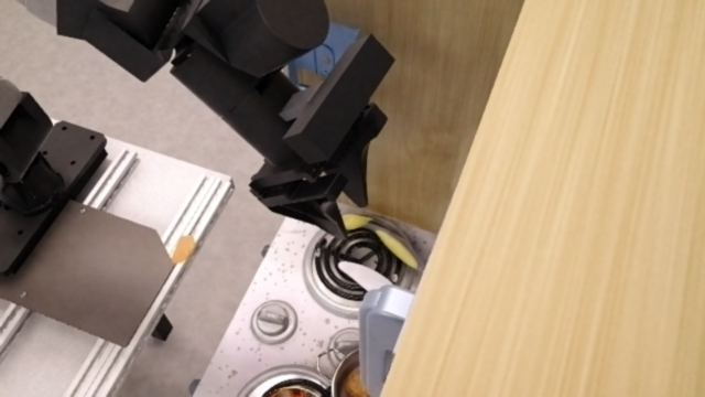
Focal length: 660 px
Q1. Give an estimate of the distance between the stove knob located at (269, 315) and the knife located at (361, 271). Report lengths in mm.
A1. Around 116 millimeters

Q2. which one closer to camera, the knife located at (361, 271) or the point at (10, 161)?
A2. The point at (10, 161)

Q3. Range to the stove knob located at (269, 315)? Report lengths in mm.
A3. Around 744 millimeters

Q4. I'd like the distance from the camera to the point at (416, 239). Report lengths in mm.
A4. Around 818 millimeters

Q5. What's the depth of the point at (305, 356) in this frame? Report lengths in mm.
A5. Around 741 millimeters

